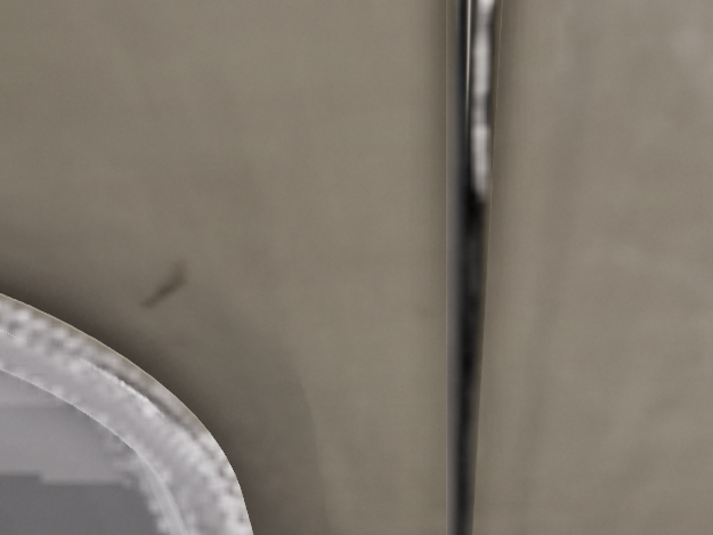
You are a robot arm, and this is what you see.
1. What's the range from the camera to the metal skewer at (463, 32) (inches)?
1.0 inches.
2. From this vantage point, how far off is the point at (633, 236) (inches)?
2.2 inches.
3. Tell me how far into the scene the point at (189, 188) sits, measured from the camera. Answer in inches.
2.4 inches.
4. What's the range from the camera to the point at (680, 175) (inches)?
2.1 inches.
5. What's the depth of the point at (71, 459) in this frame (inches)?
3.2 inches.
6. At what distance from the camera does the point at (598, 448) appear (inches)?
3.0 inches.
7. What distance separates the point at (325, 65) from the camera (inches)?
2.0 inches.
